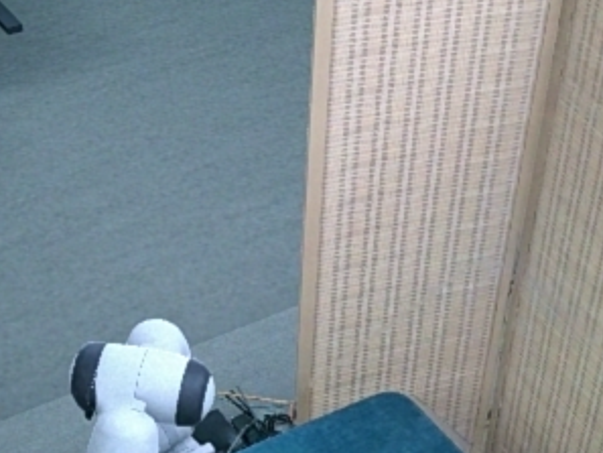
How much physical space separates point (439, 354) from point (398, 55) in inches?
31.09

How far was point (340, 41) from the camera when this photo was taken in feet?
8.19

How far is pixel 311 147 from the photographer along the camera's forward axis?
2.60 meters

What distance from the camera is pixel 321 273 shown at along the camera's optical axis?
2.79 m

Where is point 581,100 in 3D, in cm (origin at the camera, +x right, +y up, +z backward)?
(54.2, 24.3, -259.7)

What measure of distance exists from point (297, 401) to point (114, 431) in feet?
3.59

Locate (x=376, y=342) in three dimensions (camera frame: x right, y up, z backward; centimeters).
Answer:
(16.7, -25.7, -295.3)

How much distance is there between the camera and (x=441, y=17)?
100.02 inches

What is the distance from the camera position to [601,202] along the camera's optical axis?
260.3 centimetres

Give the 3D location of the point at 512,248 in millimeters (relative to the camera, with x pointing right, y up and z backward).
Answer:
(462, -49, -2918)

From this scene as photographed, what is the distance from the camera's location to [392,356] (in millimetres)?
2993

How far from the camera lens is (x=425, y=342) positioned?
300.0cm

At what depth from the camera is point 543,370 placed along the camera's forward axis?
9.629 ft

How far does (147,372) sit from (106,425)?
0.10 meters

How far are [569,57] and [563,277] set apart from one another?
467 mm

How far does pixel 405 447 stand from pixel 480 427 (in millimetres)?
518

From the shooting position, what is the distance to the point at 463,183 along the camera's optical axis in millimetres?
2781

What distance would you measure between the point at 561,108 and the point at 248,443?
5.066ft
